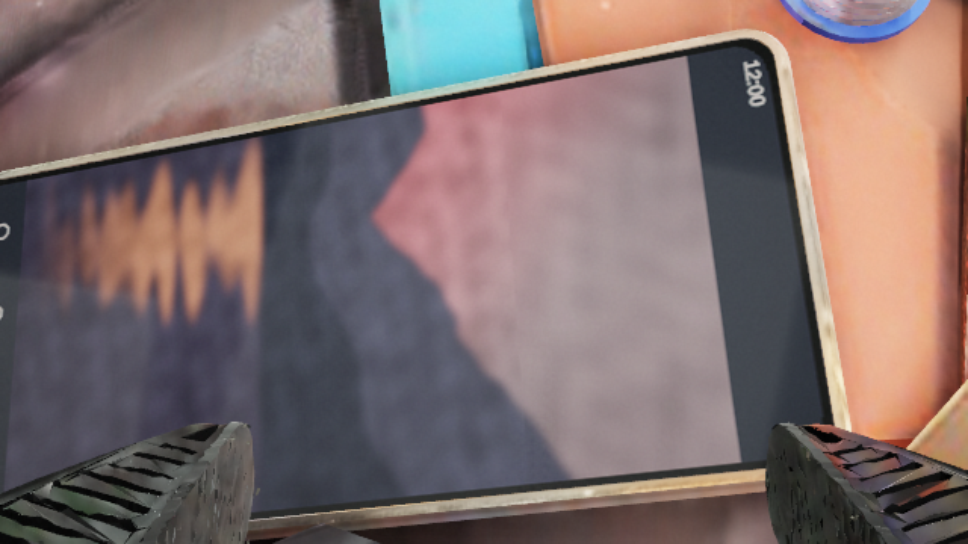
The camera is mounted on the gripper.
Input: Is point <273, 454> still farther away than 12 centimeters along the line the tool tip is pointing? Format: JSON
Output: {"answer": false}
Input: Is point <655, 11> still farther away than 5 centimeters along the line the tool tip is pointing? Format: JSON
Output: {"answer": true}
Input: Is point <778, 46> still farther away than 20 centimeters along the line the tool tip is pointing? Format: JSON
Output: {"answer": false}
Input: How far left/right must the TCP travel to sit in line with point <655, 11> (cm)? Roughly is fine. Format: JSON Count right as positive.
Output: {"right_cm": 3}
Input: Sideways distance, fingertips to point <778, 46> (cm)? Roughly is fine. Format: JSON Use signs: + is right.
Output: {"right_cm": 5}
Input: How far is point <273, 454> laterally from where the fingertips are (cm)? Roughly is fine. Format: JSON Count right as positive.
Output: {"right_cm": -4}
Input: Tell me the up/down offset of point <778, 46> relative to the end effector's line of sight in the wrist image. (Unit: cm) Roughly is fine. Format: JSON Positive means up.
Output: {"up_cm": 3}
Input: In the image seen by the wrist camera, must the arm shift upward or downward to aim at point <273, 454>? Format: JSON
Output: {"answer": "down"}
